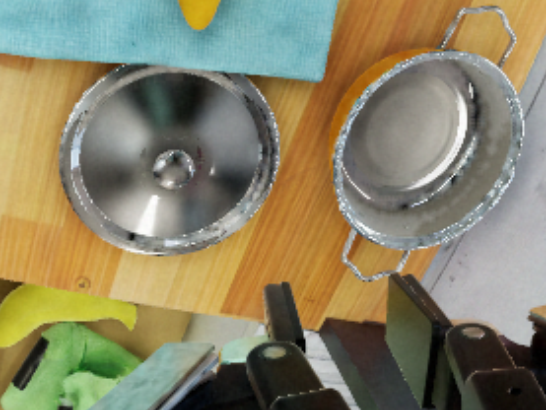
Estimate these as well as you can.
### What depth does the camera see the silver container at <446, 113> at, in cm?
29.4 cm

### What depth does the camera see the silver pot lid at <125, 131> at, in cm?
25.3 cm

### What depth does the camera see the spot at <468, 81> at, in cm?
28.6 cm

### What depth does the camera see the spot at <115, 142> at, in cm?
25.5 cm

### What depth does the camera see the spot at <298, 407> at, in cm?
9.5 cm

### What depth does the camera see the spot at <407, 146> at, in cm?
29.8 cm

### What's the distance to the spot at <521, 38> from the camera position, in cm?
28.6 cm

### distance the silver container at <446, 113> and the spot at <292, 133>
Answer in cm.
8.0 cm

